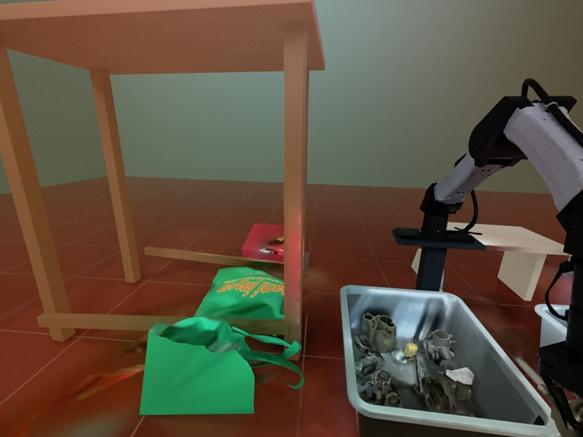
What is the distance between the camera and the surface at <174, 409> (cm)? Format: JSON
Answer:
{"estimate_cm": 51.6}
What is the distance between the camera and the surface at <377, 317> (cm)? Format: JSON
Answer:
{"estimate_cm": 73.8}
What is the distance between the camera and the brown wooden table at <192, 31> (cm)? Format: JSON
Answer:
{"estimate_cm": 53.0}
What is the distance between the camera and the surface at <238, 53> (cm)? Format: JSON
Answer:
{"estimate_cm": 67.4}
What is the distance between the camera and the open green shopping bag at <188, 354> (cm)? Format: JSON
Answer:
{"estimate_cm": 46.1}
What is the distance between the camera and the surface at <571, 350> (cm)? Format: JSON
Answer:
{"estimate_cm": 32.8}
